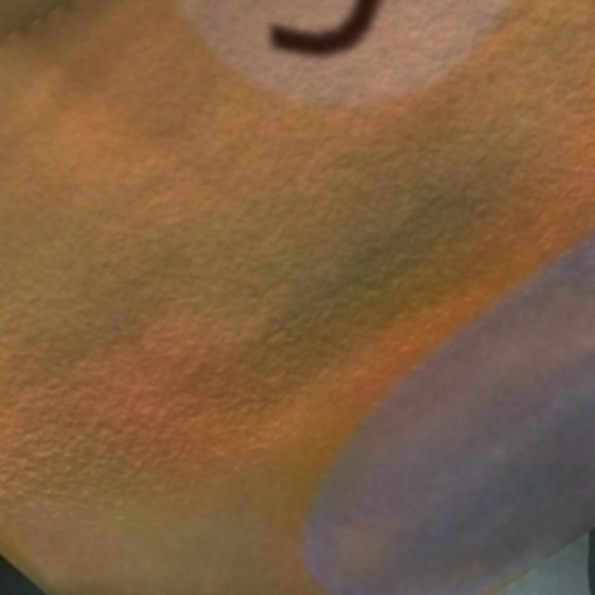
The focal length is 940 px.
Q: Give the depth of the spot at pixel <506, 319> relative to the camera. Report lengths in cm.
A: 9
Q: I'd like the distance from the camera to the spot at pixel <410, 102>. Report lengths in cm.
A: 8
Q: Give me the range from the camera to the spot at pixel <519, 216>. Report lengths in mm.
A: 85
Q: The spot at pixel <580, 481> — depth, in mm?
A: 115
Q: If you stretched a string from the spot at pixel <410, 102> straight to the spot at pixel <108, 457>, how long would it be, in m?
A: 0.04
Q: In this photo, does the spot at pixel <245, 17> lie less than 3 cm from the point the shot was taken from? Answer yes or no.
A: No.
